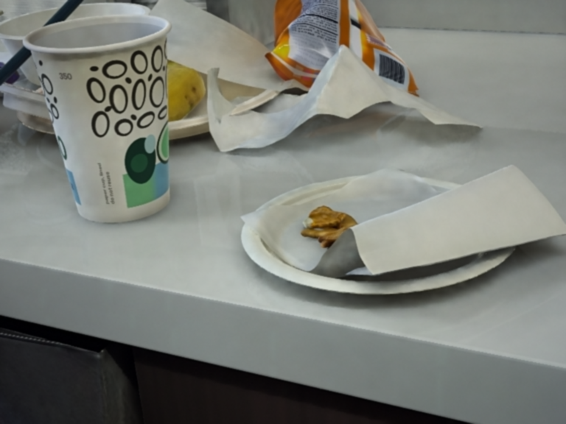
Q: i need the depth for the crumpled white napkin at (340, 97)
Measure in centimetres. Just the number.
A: 64.5
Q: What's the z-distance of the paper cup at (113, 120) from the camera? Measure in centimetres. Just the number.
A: 54.0
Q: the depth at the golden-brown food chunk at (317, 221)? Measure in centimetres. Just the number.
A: 52.0
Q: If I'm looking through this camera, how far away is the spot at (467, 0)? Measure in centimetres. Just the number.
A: 95.2
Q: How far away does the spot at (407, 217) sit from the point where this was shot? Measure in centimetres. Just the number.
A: 44.3
